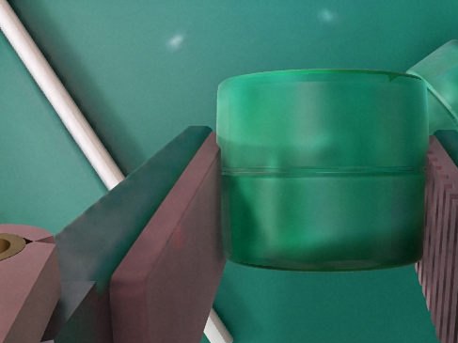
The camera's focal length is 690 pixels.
Q: fingertips—the long white stick at (47, 72) distance?
A: About 3.6 inches
